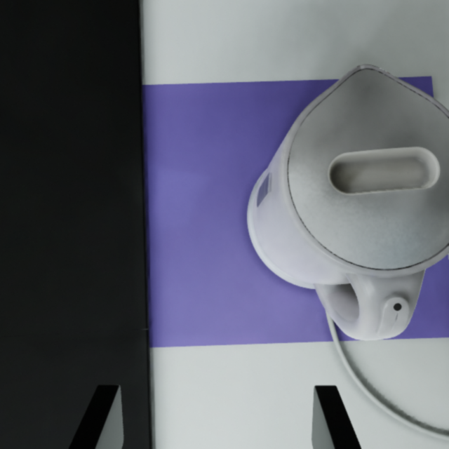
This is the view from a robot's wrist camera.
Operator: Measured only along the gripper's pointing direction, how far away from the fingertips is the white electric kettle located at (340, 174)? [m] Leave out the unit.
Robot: 0.143
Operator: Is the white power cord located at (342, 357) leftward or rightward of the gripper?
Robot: right
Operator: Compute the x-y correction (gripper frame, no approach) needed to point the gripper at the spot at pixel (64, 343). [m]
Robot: left by 0.147, then down by 0.115
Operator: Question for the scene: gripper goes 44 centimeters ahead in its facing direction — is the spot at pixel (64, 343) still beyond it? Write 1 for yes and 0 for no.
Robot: 0
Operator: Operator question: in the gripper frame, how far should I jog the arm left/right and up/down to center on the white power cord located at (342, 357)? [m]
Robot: right by 0.113, then down by 0.128
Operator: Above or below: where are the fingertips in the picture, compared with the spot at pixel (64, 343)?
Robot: below
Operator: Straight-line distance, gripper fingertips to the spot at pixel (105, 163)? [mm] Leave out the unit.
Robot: 337
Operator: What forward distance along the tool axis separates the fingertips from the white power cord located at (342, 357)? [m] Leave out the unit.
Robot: 0.248
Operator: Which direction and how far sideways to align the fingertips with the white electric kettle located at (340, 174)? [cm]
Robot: right by 7.3
